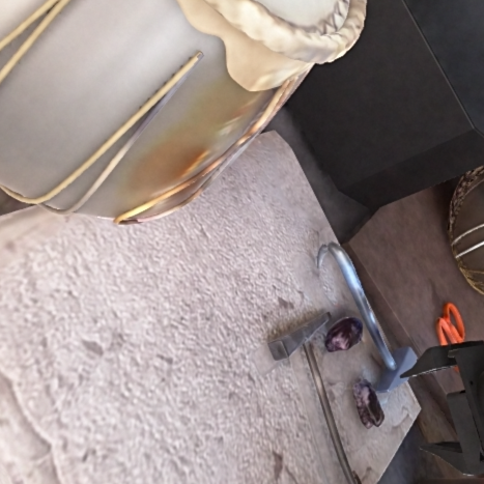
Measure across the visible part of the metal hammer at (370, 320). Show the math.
True span ≈ 19.9 cm
Edge pixels: (333, 241), (401, 384)
Span in the image = √((401 - 333)² + (384 - 241)²) = 158 px
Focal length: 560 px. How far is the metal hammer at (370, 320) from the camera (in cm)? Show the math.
Depth = focal length × true span / span in the image = 560 × 19.9 / 158 = 70.5 cm
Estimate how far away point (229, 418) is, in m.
0.528
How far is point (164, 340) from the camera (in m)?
0.508
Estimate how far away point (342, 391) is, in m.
0.650
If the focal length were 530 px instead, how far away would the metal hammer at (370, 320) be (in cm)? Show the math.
Depth = focal length × true span / span in the image = 530 × 19.9 / 158 = 66.8 cm
